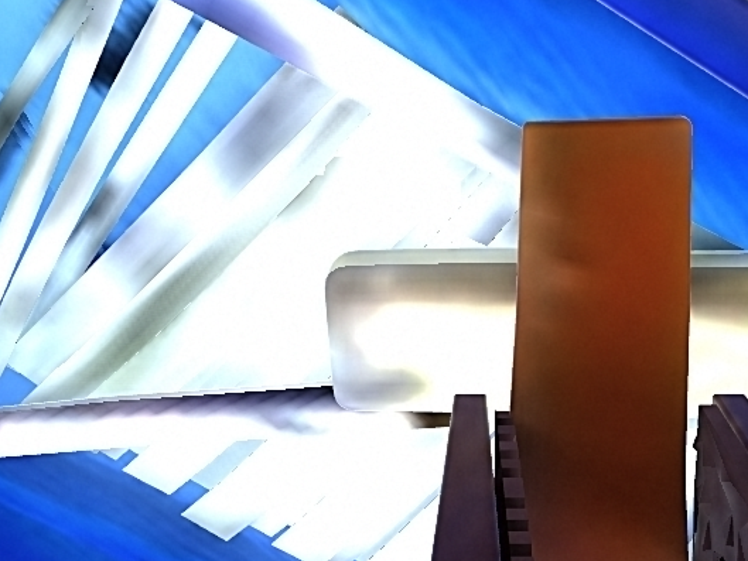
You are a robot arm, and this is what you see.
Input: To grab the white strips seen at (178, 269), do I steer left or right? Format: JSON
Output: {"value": "left"}
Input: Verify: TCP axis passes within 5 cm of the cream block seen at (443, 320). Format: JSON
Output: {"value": true}
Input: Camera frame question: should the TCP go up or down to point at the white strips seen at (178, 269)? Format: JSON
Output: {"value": "up"}
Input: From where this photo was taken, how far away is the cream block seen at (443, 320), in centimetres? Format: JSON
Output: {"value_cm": 13.9}
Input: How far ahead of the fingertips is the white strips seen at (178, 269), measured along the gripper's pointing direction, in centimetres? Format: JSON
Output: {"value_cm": 4.1}
